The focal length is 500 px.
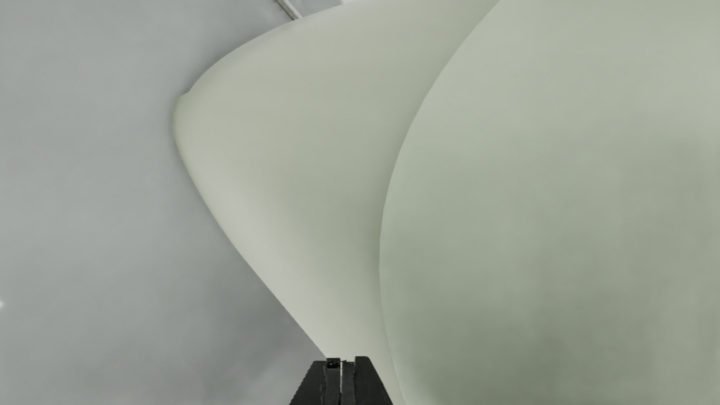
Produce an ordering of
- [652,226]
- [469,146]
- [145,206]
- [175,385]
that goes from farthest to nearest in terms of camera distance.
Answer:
[175,385], [145,206], [469,146], [652,226]

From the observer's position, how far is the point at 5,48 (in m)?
0.336

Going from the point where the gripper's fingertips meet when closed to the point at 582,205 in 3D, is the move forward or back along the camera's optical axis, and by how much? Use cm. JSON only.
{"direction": "back", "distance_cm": 2.8}

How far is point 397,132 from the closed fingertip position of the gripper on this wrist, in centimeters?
5.6

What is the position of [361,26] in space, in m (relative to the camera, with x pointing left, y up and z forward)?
(-0.001, 0.068, 0.191)

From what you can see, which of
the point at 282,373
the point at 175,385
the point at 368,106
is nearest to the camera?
the point at 368,106

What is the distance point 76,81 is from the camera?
1.187ft

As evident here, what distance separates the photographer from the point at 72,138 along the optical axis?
0.369 m

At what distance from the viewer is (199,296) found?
1.470 ft

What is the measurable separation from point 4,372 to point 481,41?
443 millimetres

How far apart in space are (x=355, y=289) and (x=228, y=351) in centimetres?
37.9

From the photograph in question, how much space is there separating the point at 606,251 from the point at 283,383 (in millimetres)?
500

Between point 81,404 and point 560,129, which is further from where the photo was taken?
point 81,404

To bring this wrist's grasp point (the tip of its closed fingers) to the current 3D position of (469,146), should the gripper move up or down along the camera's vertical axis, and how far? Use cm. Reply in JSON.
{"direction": "up", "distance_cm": 4.5}

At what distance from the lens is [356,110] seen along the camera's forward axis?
137mm

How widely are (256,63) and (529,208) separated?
22.1cm

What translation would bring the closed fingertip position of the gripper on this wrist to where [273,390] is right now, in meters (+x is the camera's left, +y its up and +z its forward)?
(0.086, -0.159, 0.417)

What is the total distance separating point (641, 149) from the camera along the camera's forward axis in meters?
0.066

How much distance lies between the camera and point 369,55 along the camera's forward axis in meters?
0.155

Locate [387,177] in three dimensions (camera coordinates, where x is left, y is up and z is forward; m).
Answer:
(-0.006, 0.006, 0.113)

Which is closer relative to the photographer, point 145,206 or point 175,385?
point 145,206

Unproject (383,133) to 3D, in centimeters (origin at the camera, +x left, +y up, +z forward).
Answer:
(-0.6, 1.7, 12.0)

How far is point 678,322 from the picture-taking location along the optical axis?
0.208 ft

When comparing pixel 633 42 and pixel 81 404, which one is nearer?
pixel 633 42

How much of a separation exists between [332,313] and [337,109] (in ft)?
0.241

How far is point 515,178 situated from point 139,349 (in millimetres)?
436

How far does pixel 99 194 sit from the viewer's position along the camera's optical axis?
387mm
